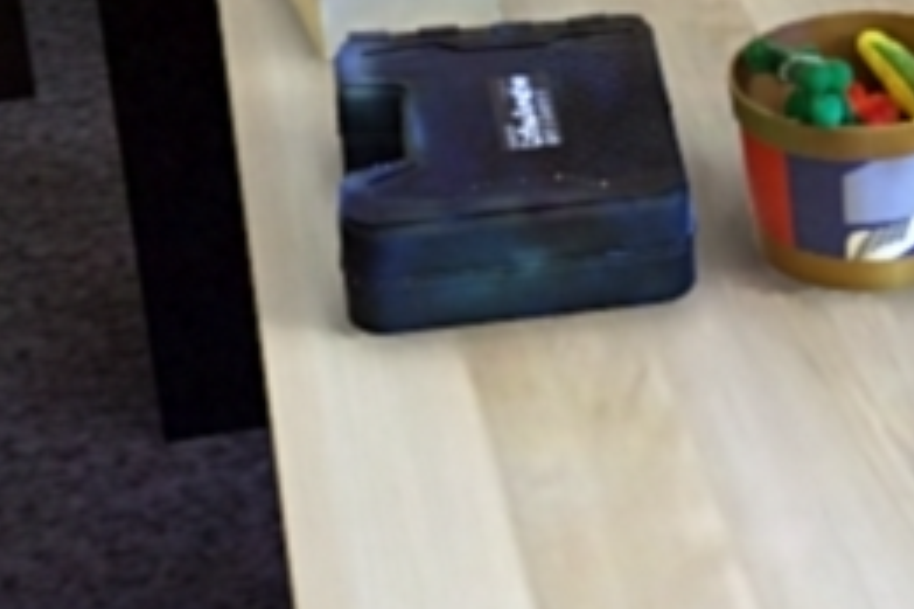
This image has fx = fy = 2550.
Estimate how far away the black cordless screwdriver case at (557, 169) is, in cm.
126.4
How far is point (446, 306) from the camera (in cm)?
125.3
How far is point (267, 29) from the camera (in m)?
1.59
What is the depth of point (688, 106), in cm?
148.0
